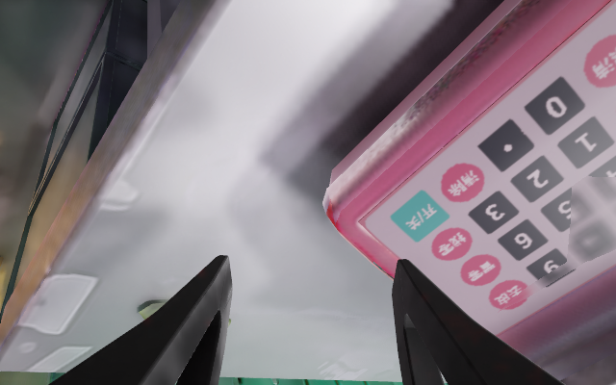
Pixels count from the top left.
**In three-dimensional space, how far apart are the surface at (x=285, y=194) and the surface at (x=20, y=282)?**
Taking depth into account, the surface at (x=285, y=194) and the surface at (x=20, y=282) are 17.1 cm apart.

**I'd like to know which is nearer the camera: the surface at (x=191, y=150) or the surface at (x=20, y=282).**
Of the surface at (x=191, y=150) and the surface at (x=20, y=282), the shallower in depth is the surface at (x=191, y=150).

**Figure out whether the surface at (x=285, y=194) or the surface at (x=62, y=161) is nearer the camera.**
Weighing the surface at (x=62, y=161) against the surface at (x=285, y=194) for camera distance, the nearer is the surface at (x=285, y=194).

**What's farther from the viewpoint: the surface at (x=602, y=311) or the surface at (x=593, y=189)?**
Of the surface at (x=602, y=311) and the surface at (x=593, y=189), the one sitting further away is the surface at (x=602, y=311).

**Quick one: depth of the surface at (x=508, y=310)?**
In this image, the depth of the surface at (x=508, y=310) is roughly 15.5 cm.

